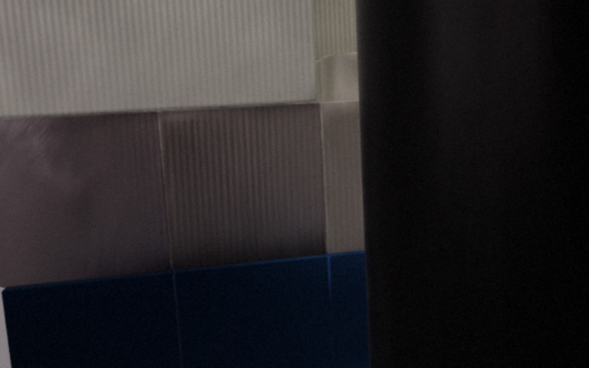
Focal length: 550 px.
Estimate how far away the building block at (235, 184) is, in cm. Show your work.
Physical size: about 14.9 cm
Opposite edges: (165, 190), (322, 177)
Size in pixels = sqrt((322 - 165)^2 + (190 - 177)^2) = 158 px
Distance = focal length * physical size / size in pixels = 550 * 14.9 / 158 = 51.9 cm
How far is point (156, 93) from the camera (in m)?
0.497
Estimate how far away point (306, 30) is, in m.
0.517
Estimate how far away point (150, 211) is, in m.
0.510
